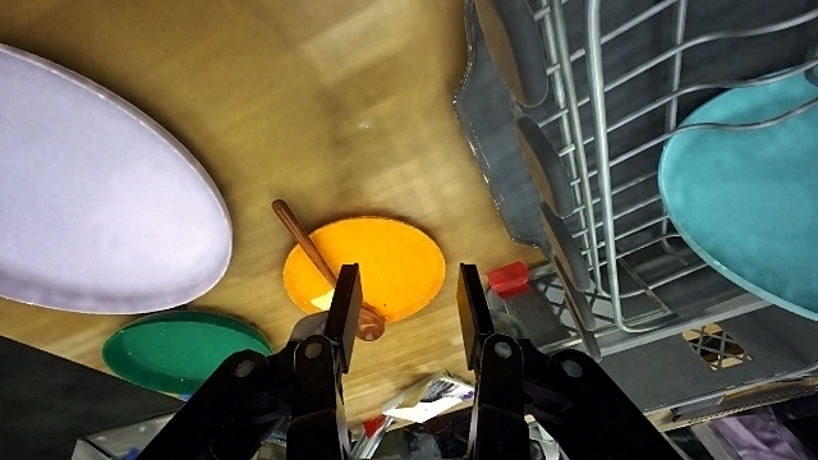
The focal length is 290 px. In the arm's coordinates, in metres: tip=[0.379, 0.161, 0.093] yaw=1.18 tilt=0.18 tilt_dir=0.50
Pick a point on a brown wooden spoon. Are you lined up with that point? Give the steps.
Brown wooden spoon: at (295, 233)
Spot straight below the gripper: (385, 147)
Offset right in the image ≈ -0.085 m
Offset up in the image ≈ -0.066 m
Image right, in the arm's axes = (cos(yaw), sin(yaw)) = (cos(1.18), sin(1.18)) = (0.381, 0.925)
Image up, in the arm's axes = (-sin(yaw), cos(yaw)) = (-0.925, 0.381)
Move = offset right × image right + offset up × image up = -0.085 × (0.381, 0.925) + (-0.066) × (-0.925, 0.381) = (0.029, -0.104) m
Goal = tip + move = (0.379, 0.161) + (0.029, -0.104) = (0.408, 0.057) m
Distance to move = √(0.029² + (-0.104)²) = 0.108 m
Lined up (within 0.02 m)? 0.108 ≥ 0.02, so no
